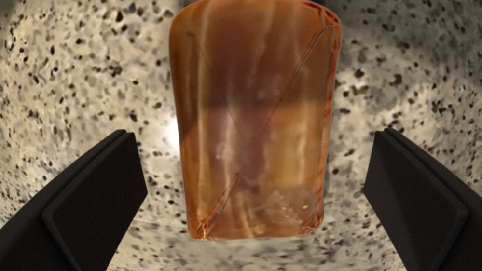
Where do I need to move, side to side and up and down, to be pointing at pixel (419, 113)? In centimetres, please. No need to be exact. Tell me briefly. -> 8 centimetres right and 1 centimetre up, roughly.
Pixel (174, 187) is to the right of the end effector, true? -> no
Is the amber brown soap bar seen at (250, 179) on the gripper's line, within 3 centimetres? -> yes
What's the along-axis gap between the gripper tips and pixel (419, 113)? In centimetres, please. No need to be exact. Tell me briefly. -> Roughly 4 centimetres.
What forward advance puts the fingertips level with pixel (174, 187)? In centimetres, please. No need to be exact. Tell me briefly. -> Something like 4 centimetres.
